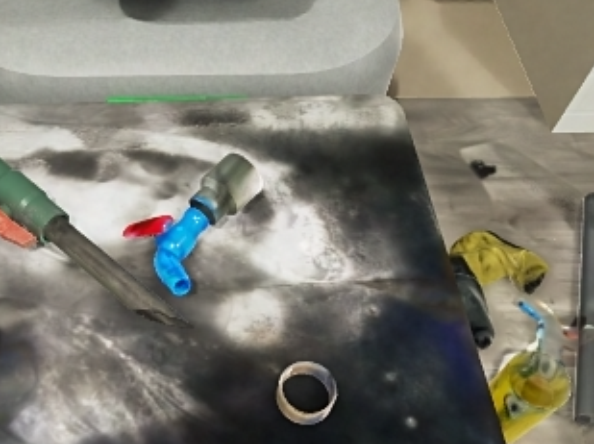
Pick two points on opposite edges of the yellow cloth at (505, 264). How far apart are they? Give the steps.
Actual size: about 12.3 cm
Edge pixels: (453, 245), (543, 278)
Size in the image = sqrt((543 - 453)^2 + (278 - 245)^2) = 96 px
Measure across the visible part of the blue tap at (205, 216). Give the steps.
Actual size: about 12.1 cm
Edge pixels: (153, 262), (257, 172)
Size in the image = sqrt((257 - 153)^2 + (262 - 172)^2) = 138 px
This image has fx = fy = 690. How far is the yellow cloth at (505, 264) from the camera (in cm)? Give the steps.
Depth = focal length * actual size / size in the image = 690 * 12.3 / 96 = 88.4 cm
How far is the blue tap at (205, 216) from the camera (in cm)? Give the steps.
Depth = focal length * actual size / size in the image = 690 * 12.1 / 138 = 60.5 cm
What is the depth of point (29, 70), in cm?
75.2
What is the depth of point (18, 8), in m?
0.78
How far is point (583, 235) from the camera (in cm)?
95.5
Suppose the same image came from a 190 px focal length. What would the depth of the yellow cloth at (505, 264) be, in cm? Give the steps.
Depth = focal length * actual size / size in the image = 190 * 12.3 / 96 = 24.3 cm
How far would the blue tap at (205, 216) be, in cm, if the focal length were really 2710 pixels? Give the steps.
Depth = focal length * actual size / size in the image = 2710 * 12.1 / 138 = 237.6 cm
